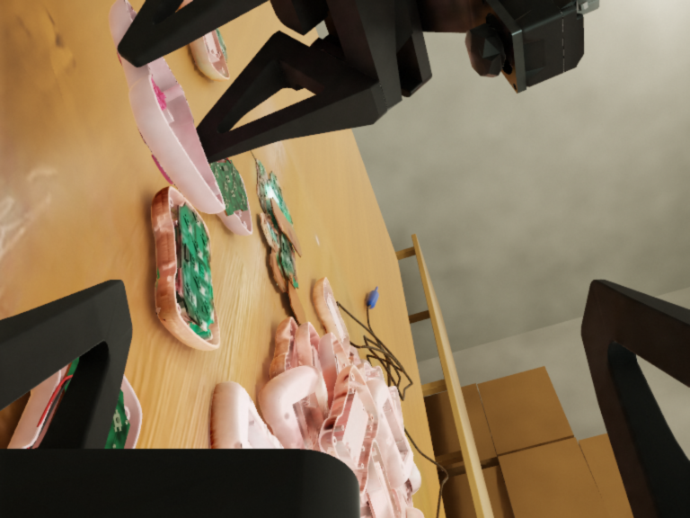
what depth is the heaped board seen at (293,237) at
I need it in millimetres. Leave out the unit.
664
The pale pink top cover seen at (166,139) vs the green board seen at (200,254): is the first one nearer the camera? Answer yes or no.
Yes
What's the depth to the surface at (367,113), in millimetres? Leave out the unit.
281
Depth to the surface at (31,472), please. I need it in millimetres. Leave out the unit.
65
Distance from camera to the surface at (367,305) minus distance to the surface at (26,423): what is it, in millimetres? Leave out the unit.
877
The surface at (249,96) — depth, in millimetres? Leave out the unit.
292
